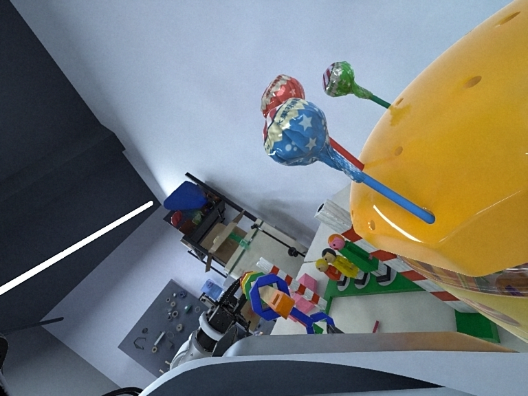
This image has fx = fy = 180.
What's the image-vertical offset of the green lollipop at pixel x=340, y=84 from the gripper's line in the wrist camera? Answer in cm. Answer: up by 16.6
What's the image-vertical offset of the surface at x=516, y=338 from the gripper's line in the wrist camera? Answer in cm. Answer: down by 5.7
What's the image-vertical offset of the surface at x=397, y=108 from the gripper's line in the wrist camera? Answer in cm. Answer: up by 13.0
Hey, is the hand aimed at the blue hanger at pixel x=267, y=279 to within about 2 centimeters? Yes or no? Answer: yes
What's the sideways correction so the jaws line up with the green lollipop at pixel x=340, y=84? Answer in cm. Answer: right by 5.1
Is the separation between the surface at x=381, y=282 and the tool tip below 60 centimeters? Yes or no? Answer: yes
